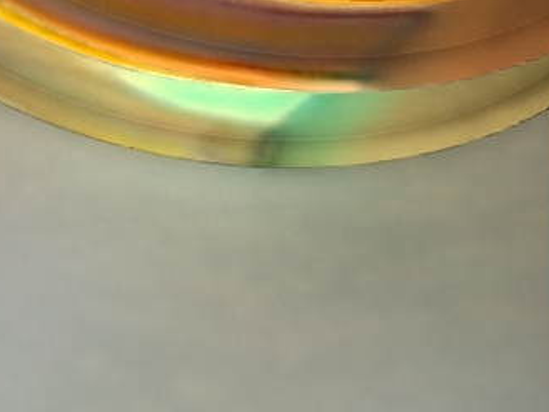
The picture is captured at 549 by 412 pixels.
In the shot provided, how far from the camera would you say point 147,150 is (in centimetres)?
57.0

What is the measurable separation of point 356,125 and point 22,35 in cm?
4.3

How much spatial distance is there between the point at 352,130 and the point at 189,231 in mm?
27

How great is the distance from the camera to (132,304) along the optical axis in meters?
0.55

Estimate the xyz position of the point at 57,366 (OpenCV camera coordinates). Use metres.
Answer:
(-0.026, 0.019, 0.543)

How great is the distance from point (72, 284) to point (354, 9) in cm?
4.8

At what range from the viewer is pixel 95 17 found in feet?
1.85

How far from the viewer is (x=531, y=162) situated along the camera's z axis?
0.58 m

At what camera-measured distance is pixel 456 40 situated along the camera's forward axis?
22.35 inches

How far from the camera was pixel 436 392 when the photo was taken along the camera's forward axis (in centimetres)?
54.9

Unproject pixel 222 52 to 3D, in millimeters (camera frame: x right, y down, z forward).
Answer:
(-6, -19, 561)

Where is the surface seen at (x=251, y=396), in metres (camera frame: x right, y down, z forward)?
(-0.003, 0.023, 0.544)

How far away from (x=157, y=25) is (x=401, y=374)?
5.3cm

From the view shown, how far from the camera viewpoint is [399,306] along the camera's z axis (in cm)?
55.8

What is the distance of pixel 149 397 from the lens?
541mm

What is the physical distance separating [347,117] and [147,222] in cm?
3.0

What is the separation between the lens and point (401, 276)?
0.56m

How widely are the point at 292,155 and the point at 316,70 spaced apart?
1.5 centimetres
